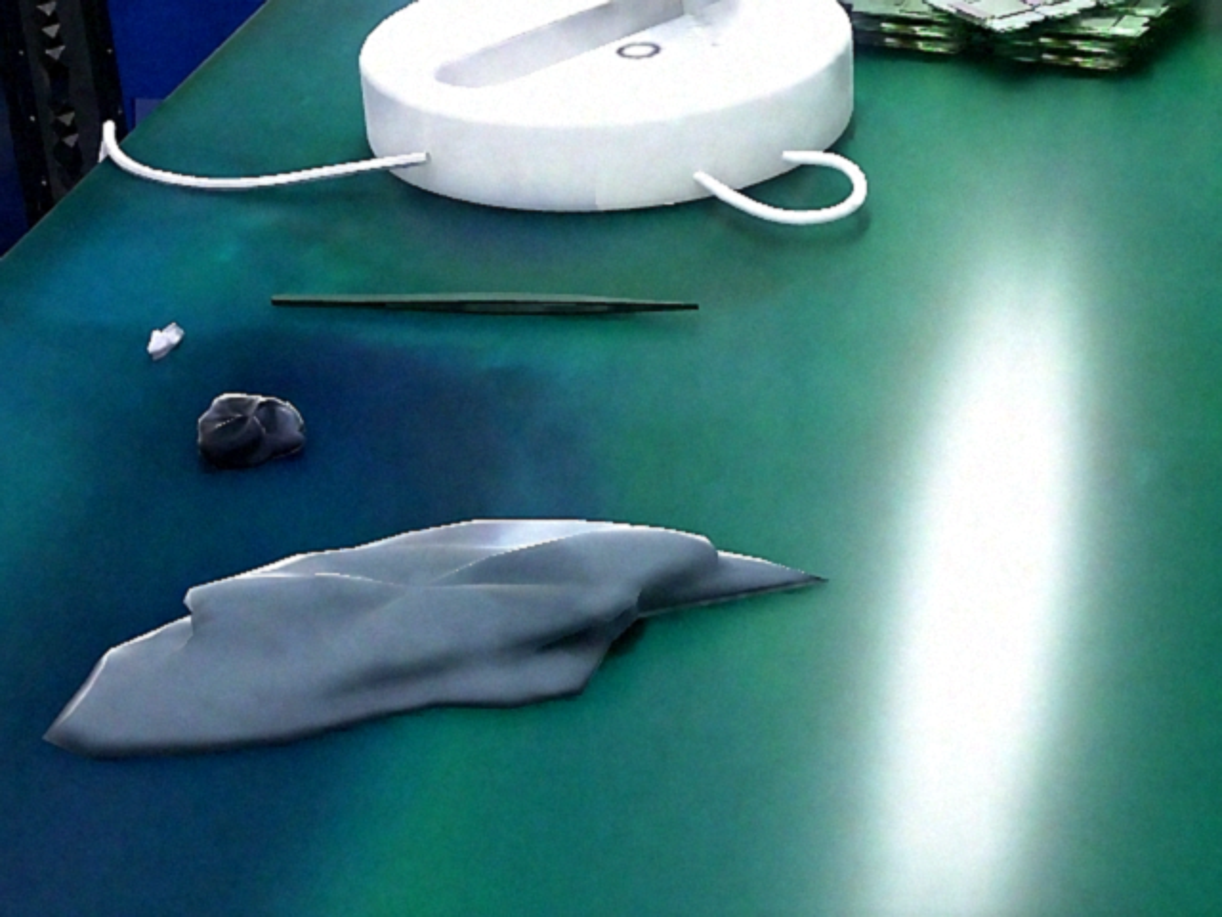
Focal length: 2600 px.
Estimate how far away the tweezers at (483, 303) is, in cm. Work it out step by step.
Actual size ≈ 11.5 cm
Edges: (271, 303), (681, 303)
Apparent size = 681 - 271 = 410 px
Depth = focal length × actual size / apparent size = 2600 × 11.5 / 410 = 72.9 cm
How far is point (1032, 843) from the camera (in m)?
0.48
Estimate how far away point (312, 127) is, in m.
0.85
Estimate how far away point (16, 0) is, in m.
1.48
